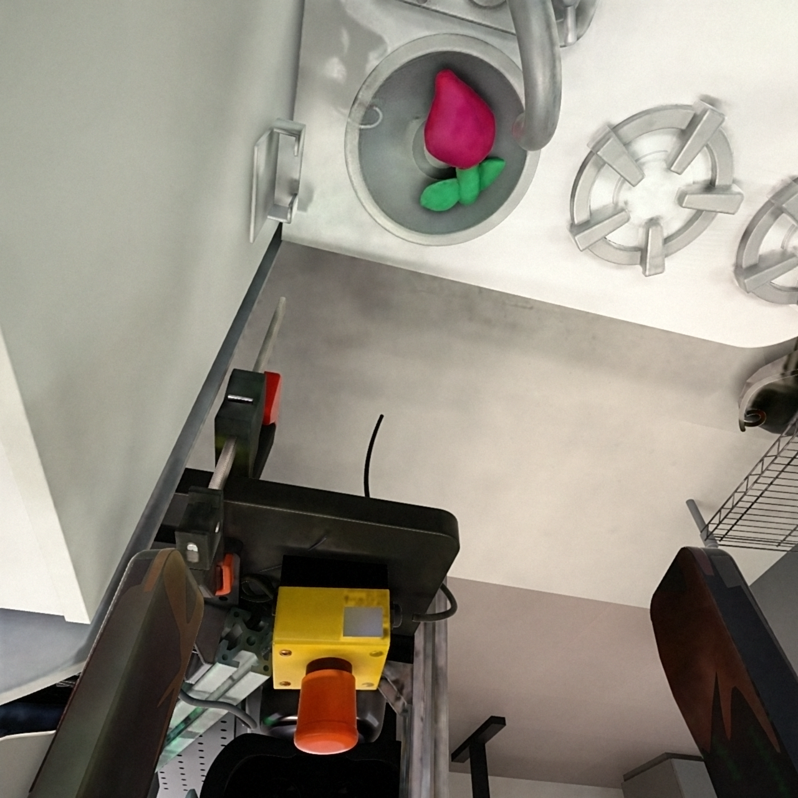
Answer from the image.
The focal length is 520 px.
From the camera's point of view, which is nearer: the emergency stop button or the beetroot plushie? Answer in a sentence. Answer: Between the beetroot plushie and the emergency stop button, the nearer to the camera turns out to be the emergency stop button.
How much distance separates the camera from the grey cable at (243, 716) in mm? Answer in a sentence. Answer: The estimated depth of the grey cable at (243, 716) from the camera is 390 mm.
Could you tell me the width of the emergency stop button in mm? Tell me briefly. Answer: The emergency stop button has a width of 72 mm.
